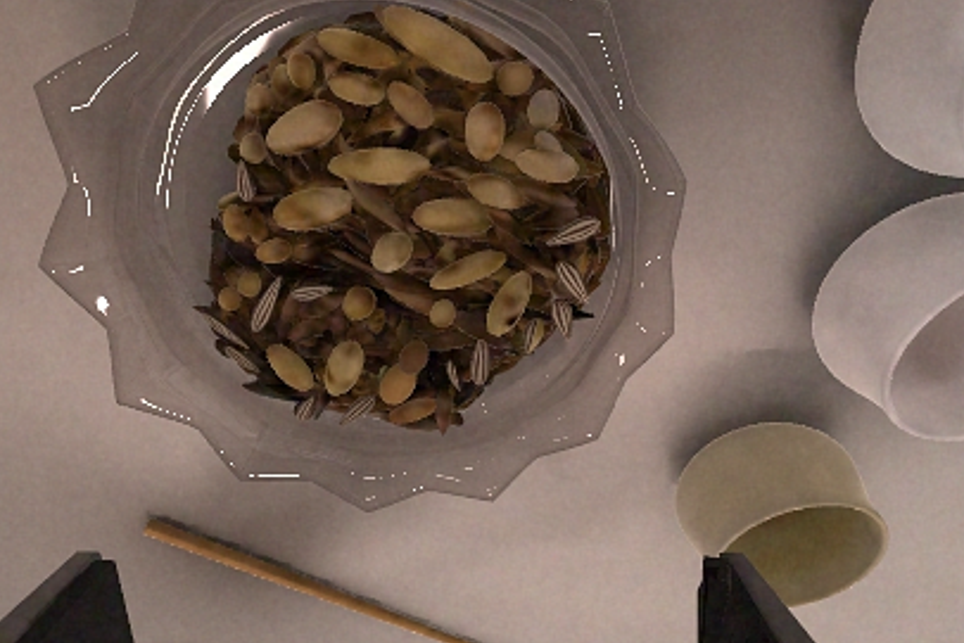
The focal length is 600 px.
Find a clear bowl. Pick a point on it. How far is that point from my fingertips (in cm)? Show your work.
Where the fingertips would meet: pixel (410, 605), depth ≈ 10.1 cm
Clear bowl: pixel (172, 96), depth ≈ 17.4 cm
Forward = object depth - fingertip depth = 17.4 - 10.1 = 7.3 cm
Right of the fingertips ≈ -7.7 cm
Down from the fingertips ≈ -12.1 cm
Straight-line distance = √(forward² + right² + down²) = √(7.3² + (-7.7)² + (-12.1)²) = 16.1 cm
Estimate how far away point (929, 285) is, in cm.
17.6
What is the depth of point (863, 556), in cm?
24.8
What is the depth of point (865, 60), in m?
0.163
